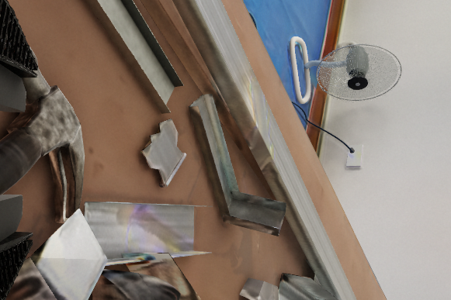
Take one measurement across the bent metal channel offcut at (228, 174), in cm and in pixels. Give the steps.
Physical span: about 14.1 cm
Opposite edges: (191, 120), (269, 234)
Span in the image = sqrt((269 - 191)^2 + (234 - 120)^2) = 138 px
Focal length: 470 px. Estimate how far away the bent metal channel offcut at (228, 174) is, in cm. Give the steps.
Distance = focal length * physical span / span in the image = 470 * 14.1 / 138 = 48.0 cm
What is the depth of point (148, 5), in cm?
40.9
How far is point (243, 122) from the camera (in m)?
0.499
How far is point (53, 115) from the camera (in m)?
0.288
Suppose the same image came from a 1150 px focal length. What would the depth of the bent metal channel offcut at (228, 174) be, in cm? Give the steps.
Distance = focal length * physical span / span in the image = 1150 * 14.1 / 138 = 117.5 cm
